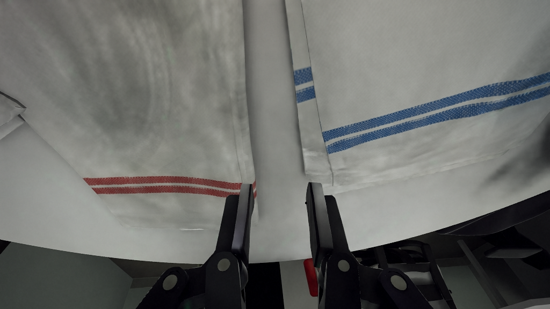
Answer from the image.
The point at <56, 158> sits 7.6 inches from the gripper's fingertips.
Seen from the wrist camera, the point at <166, 56> is offset from the fingertips by 2.6 inches to the left.
The distance from the fingertips to the point at <23, 213> is 11.4 inches.
Moving straight along its axis, the tool tip reaches the level of the point at <166, 56> after 2.1 inches.
